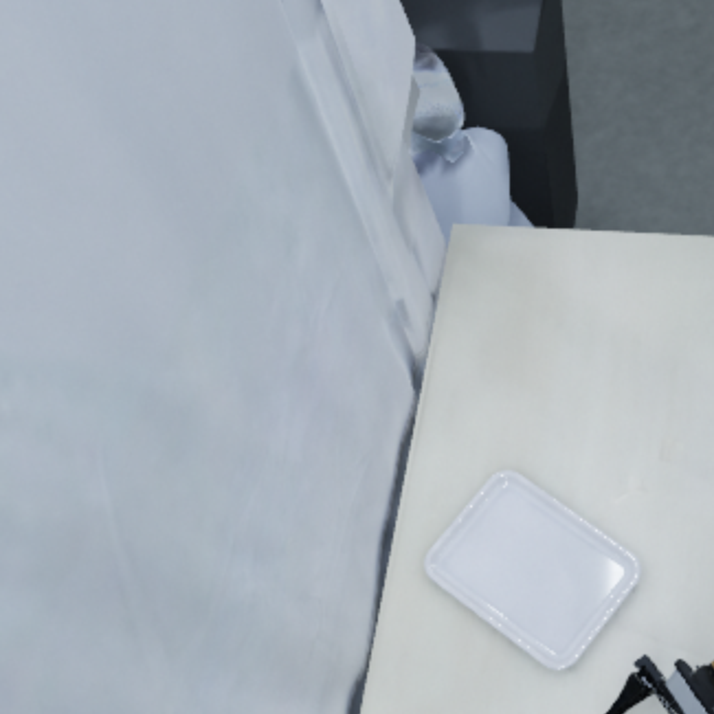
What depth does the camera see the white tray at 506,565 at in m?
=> 1.228
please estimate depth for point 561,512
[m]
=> 1.238
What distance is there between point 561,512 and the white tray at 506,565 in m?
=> 0.106
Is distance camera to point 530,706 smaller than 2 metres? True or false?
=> True.
